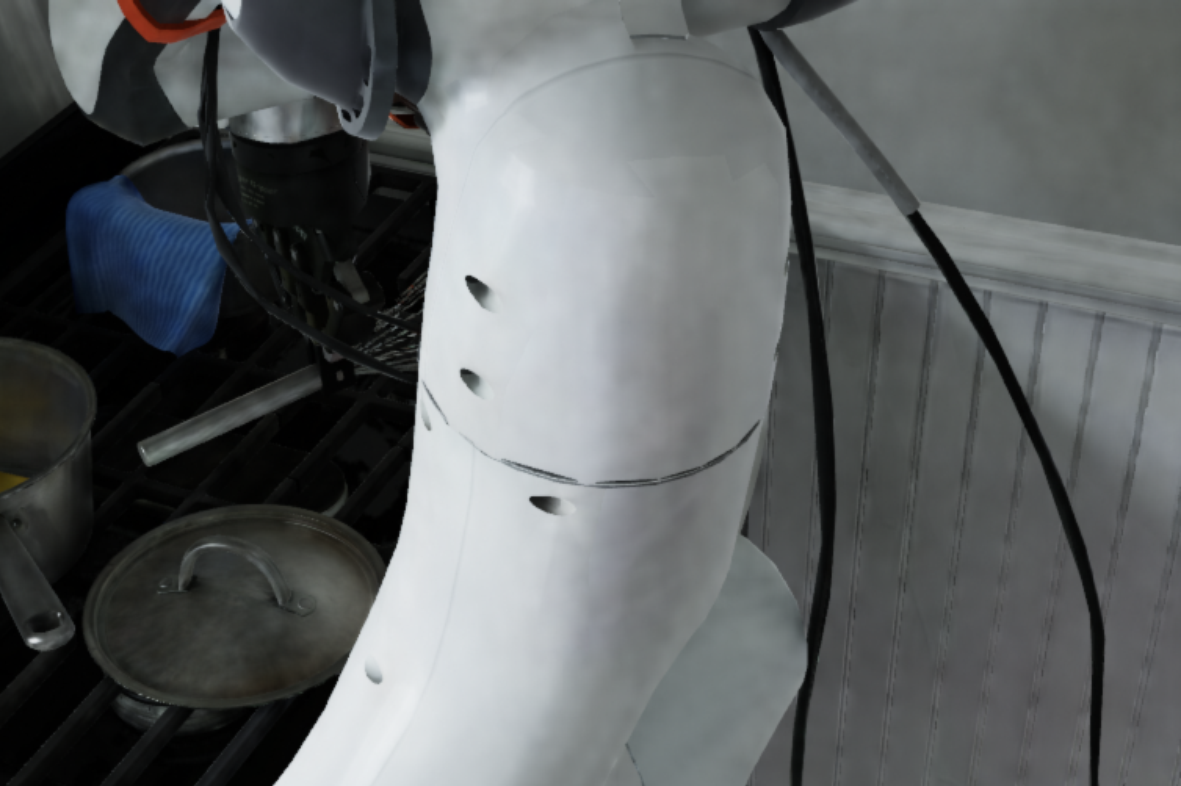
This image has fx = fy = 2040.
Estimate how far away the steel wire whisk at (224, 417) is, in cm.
122.4
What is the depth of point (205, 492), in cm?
138.2
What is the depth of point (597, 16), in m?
0.566
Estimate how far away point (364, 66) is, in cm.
57.0
